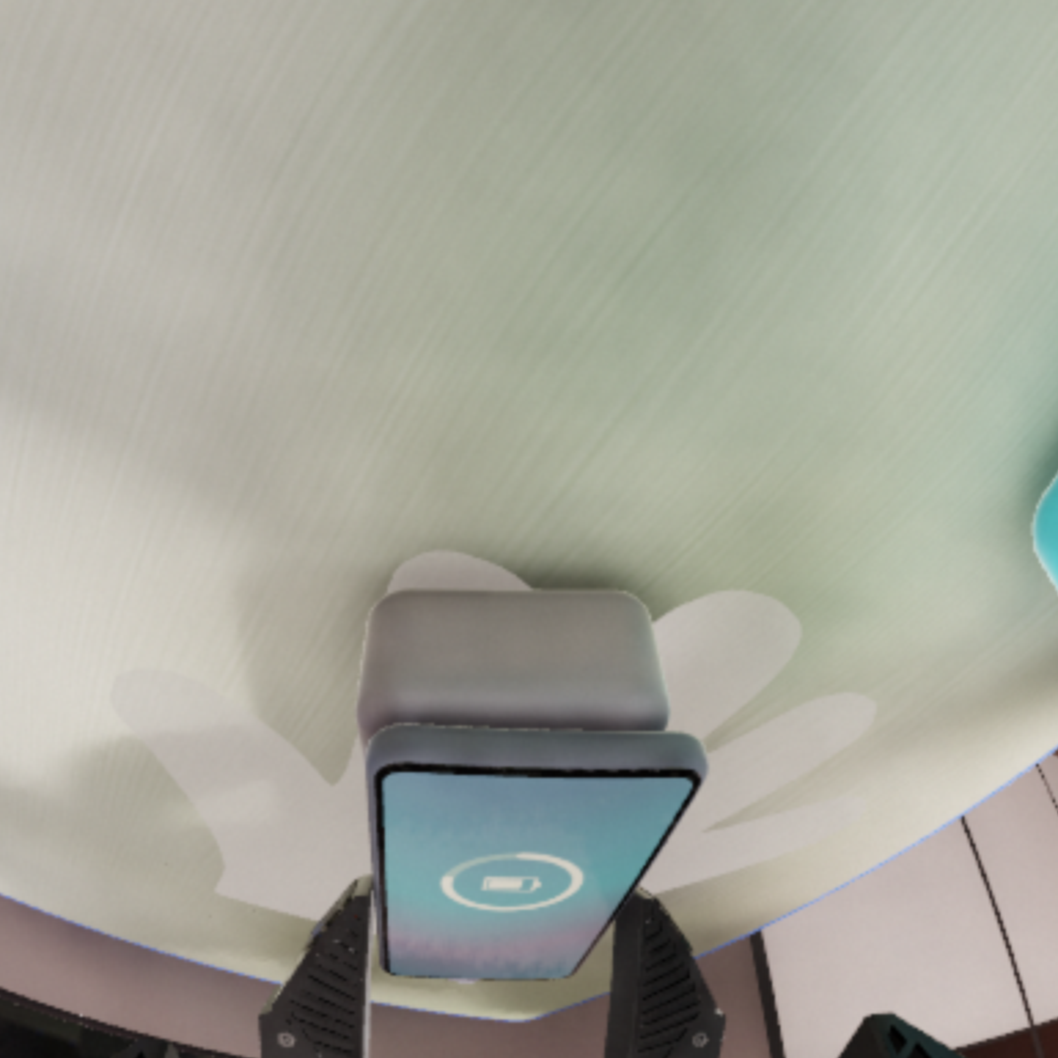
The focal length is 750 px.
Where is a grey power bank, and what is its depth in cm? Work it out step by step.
Pixel: (515, 652)
Endpoints: (360, 680), (656, 644)
Size in pixels = sqrt((656 - 360)^2 + (680 - 644)^2) = 298 px
Actual size: about 6.5 cm
Depth = focal length * actual size / size in pixels = 750 * 6.5 / 298 = 16.4 cm
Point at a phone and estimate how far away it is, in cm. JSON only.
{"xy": [504, 861], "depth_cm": 16.6}
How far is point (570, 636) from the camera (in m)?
0.16
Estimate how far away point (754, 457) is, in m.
0.15
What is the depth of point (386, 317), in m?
0.14
